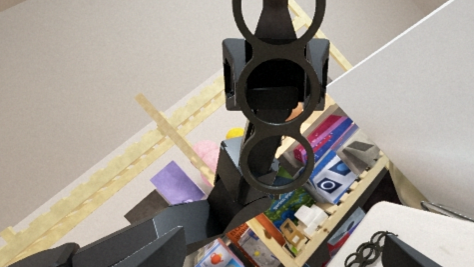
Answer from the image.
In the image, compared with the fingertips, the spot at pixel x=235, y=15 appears higher.
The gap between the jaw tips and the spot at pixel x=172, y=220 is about 41 centimeters.
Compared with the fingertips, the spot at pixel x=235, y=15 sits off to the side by 3 centimeters left.
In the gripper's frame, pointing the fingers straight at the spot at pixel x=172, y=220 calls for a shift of 20 centimeters left and 23 centimeters down.
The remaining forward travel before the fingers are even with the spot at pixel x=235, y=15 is 7 centimeters.
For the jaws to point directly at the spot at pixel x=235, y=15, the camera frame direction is up.
